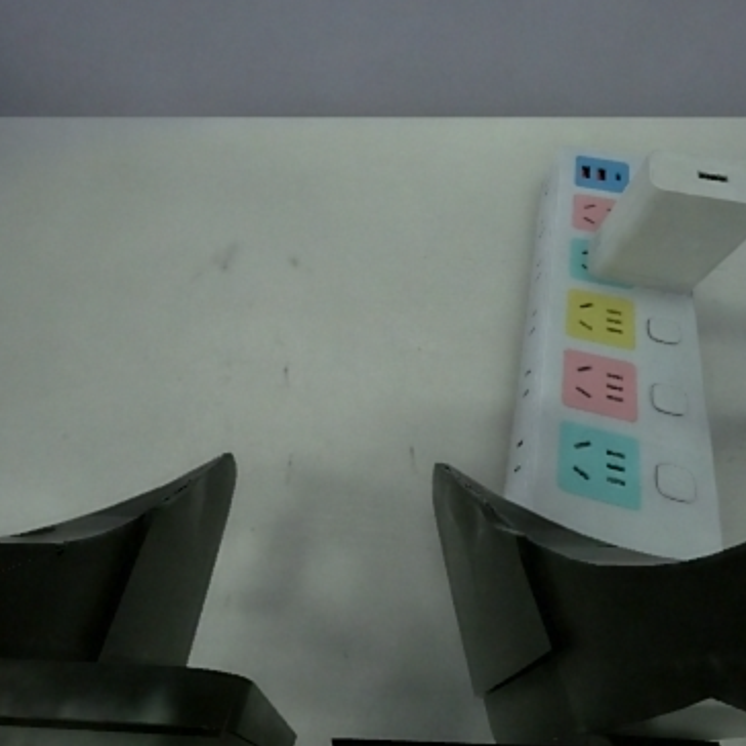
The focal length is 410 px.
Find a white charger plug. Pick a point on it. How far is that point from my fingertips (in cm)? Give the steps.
Where the fingertips would meet: pixel (332, 459), depth ≈ 14.6 cm
White charger plug: pixel (687, 203), depth ≈ 18.4 cm
Ahead = object depth − fingertip depth = 18.4 − 14.6 = 3.8 cm
Right of the fingertips ≈ 15.9 cm
Down from the fingertips ≈ -10.8 cm
Total distance = √(ahead² + right² + down²) = √(3.8² + 15.9² + (-10.8)²) = 19.6 cm
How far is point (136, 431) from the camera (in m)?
0.227
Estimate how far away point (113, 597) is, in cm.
8.0
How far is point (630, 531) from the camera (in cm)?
16.8
